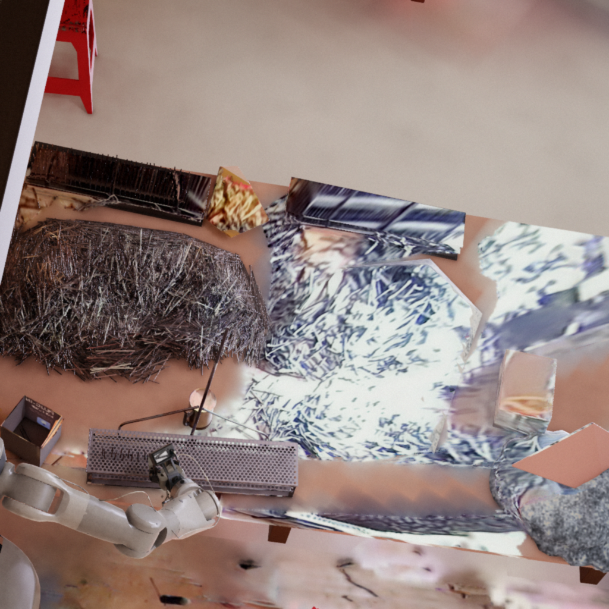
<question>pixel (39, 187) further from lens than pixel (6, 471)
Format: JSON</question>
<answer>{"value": true}</answer>
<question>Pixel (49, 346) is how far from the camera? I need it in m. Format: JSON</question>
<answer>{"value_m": 4.30}</answer>
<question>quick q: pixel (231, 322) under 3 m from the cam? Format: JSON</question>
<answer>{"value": false}</answer>
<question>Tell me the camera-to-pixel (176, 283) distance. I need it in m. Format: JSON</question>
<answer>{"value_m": 4.47}</answer>
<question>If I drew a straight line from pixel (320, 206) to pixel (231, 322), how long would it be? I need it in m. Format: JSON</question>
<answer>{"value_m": 0.56}</answer>
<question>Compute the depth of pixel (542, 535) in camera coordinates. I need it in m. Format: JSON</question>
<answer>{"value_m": 4.28}</answer>
